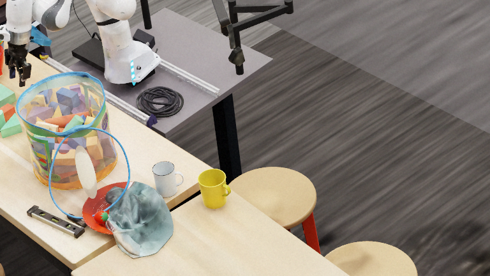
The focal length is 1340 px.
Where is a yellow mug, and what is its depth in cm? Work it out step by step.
Position in the image: (215, 182)
Opposite edges: (209, 168), (219, 207)
Apparent span = sqrt((219 - 209)^2 + (207 - 168)^2) = 40 px
Real span: about 12.9 cm
Depth = focal length * real span / apparent span = 1340 * 12.9 / 40 = 432.1 cm
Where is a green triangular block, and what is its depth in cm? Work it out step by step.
Position in the image: (11, 124)
Opposite edges: (2, 128), (19, 122)
Apparent span = sqrt((19 - 2)^2 + (128 - 122)^2) = 18 px
Real span: about 6.4 cm
Depth = focal length * real span / apparent span = 1340 * 6.4 / 18 = 476.4 cm
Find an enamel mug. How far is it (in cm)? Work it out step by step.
Position in the image: (169, 180)
Opposite edges: (165, 161), (172, 196)
Apparent span = sqrt((172 - 165)^2 + (196 - 161)^2) = 36 px
Real span: about 11.7 cm
Depth = focal length * real span / apparent span = 1340 * 11.7 / 36 = 435.5 cm
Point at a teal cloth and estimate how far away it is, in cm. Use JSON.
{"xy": [143, 230], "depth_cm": 421.8}
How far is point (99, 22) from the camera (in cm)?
485.7
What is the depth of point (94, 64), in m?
5.129
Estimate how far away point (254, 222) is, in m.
4.236
